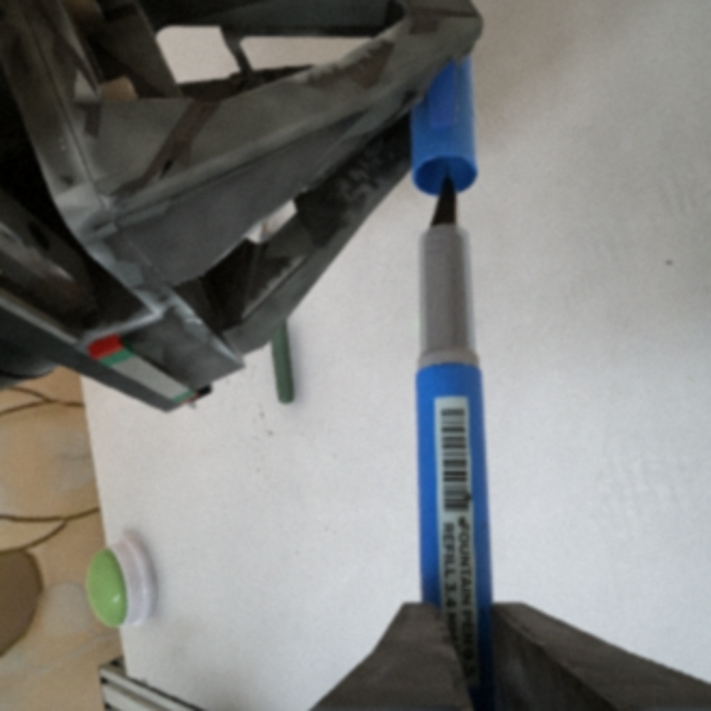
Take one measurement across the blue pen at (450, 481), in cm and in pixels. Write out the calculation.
Real size ≈ 1.2 cm
Opposite edges: (418, 482), (488, 480)
Apparent size = √((488 − 418)² + (482 − 480)²) = 70 px
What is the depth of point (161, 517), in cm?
45.4
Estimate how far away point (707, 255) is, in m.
0.162
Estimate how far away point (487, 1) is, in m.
0.208
